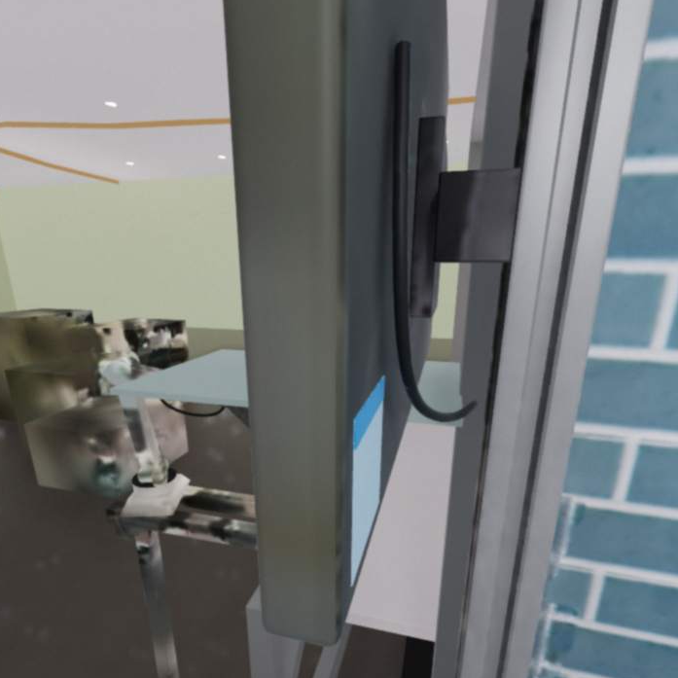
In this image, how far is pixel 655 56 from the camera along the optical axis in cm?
18.8

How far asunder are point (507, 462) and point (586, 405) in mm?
49

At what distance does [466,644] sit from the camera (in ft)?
0.771

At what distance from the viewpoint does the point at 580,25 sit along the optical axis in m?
0.196

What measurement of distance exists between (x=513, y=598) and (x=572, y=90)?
266 millimetres

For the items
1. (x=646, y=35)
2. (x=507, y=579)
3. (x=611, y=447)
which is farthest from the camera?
(x=507, y=579)

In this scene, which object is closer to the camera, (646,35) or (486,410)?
(646,35)

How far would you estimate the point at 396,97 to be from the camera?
139 mm

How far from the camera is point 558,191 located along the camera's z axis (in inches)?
8.05

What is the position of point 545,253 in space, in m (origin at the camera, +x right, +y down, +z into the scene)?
(0.101, -0.037, 0.209)

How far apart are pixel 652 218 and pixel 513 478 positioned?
5.52 inches

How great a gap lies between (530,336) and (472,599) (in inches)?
6.31

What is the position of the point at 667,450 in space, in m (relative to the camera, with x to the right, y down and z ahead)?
(0.169, 0.059, 0.204)

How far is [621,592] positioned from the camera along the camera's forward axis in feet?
0.721

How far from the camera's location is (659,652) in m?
0.219

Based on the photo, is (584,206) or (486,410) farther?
(486,410)

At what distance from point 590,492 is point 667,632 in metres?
0.100

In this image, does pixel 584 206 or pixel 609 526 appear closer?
pixel 584 206

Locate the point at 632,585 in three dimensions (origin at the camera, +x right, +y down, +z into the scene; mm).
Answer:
(170, 142, 217)

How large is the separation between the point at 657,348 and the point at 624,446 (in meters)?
0.051

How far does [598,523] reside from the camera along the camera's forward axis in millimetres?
218

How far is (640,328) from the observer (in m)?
0.201

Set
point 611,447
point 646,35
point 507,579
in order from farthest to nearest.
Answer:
point 507,579, point 611,447, point 646,35
